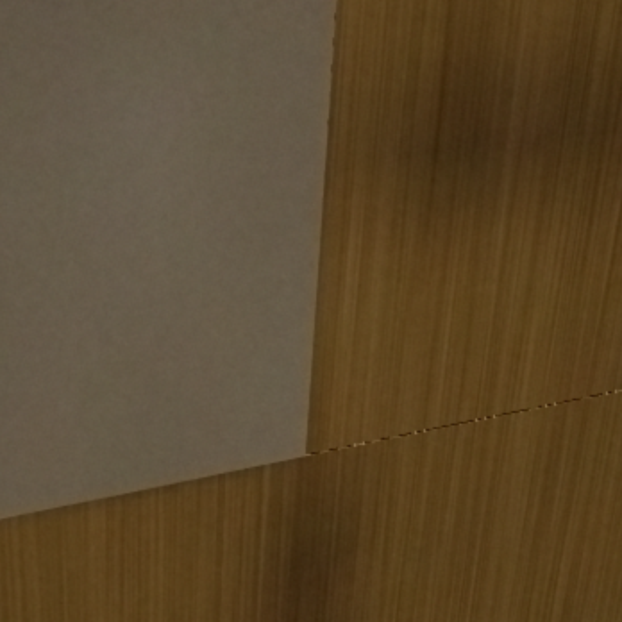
Query: Give me the direct distance from pixel column 605, row 186 to pixel column 93, row 590. Use cm. Format: JSON
Result: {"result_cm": 36.2}
Query: What distance separates pixel column 433, row 410 from pixel column 276, row 363? Use cm. Format: JSON
Result: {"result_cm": 11.4}
Query: How much is the distance from pixel column 206, row 410 to pixel column 213, row 585? Use cm. Format: JSON
Result: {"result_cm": 11.7}
Query: How far off is pixel column 276, row 363 from whoever took this picture? Use cm. Format: JSON
Result: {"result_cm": 67.9}
Query: Pixel column 206, row 410 — depth? Use cm. Format: JSON
Result: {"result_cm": 67.1}
Query: Where along the depth axis is pixel column 184, row 513, counting from the camera? Use cm. Format: JSON
Result: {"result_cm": 69.5}
Query: Work out how far pixel column 213, row 585 is from the camera's viewpoint. Use cm. Format: JSON
Result: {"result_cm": 72.6}
